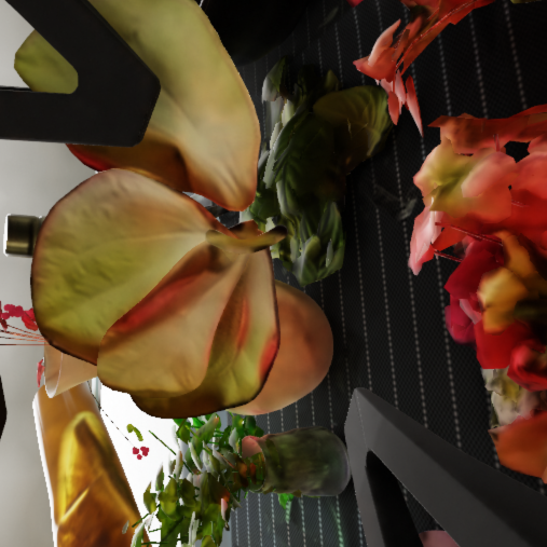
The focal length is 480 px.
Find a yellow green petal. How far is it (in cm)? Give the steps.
Pixel: (202, 333)
Edges: (137, 406), (206, 15)
Size in pixels = sqrt((206 - 137)^2 + (406 - 15)^2) = 397 px
True size ≈ 9.4 cm
Depth = focal length * true size / size in pixels = 480 * 9.4 / 397 = 11.4 cm
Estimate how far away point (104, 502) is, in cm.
64.5
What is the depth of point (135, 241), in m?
0.118
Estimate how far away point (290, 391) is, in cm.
31.0
